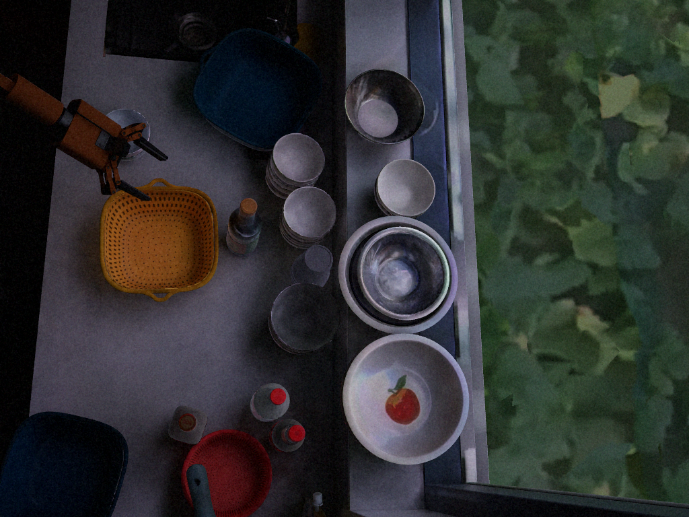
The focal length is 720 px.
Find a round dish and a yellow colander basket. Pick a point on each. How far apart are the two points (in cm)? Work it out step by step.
Round dish: at (304, 305), depth ≈ 151.0 cm
Yellow colander basket: at (173, 251), depth ≈ 153.8 cm
Gap across the image ≈ 30.5 cm
Depth gap = 153.8 - 151.0 = 2.8 cm
Distance = sqrt(gap across the image^2 + depth gap^2) = sqrt(30.5^2 + 2.8^2) = 30.6 cm
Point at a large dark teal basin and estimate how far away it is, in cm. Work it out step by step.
Position in the image: (278, 97)
Edge pixels: (200, 57), (307, 118)
Apparent size = sqrt((307 - 200)^2 + (118 - 57)^2) = 123 px
Physical size ≈ 26.5 cm
Distance from the camera = focal length * physical size / apparent size = 720 * 26.5 / 123 = 155.1 cm
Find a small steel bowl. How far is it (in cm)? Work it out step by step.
Position in the image: (402, 254)
Edge pixels: (369, 239), (437, 307)
Apparent size = sqrt((437 - 369)^2 + (307 - 239)^2) = 96 px
Physical size ≈ 17.9 cm
Distance from the camera = focal length * physical size / apparent size = 720 * 17.9 / 96 = 134.2 cm
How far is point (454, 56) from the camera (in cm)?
157.7
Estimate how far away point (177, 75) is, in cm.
164.6
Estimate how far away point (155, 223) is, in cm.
154.6
